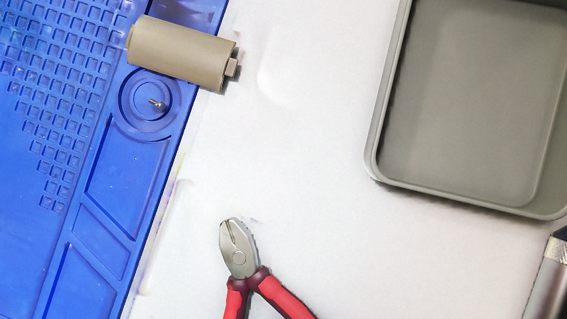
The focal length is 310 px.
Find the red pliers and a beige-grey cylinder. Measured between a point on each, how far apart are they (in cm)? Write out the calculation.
Red pliers: at (247, 267), depth ≈ 17.2 cm
Beige-grey cylinder: at (160, 49), depth ≈ 17.6 cm
Difference across the image ≈ 13.2 cm
Depth difference = 17.6 − 17.2 = 0.4 cm
Total distance = √(difference across the image² + depth difference²) = √(13.2² + 0.4²) = 13.2 cm
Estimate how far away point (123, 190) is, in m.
0.189
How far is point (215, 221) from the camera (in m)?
0.184
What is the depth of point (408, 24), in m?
0.171
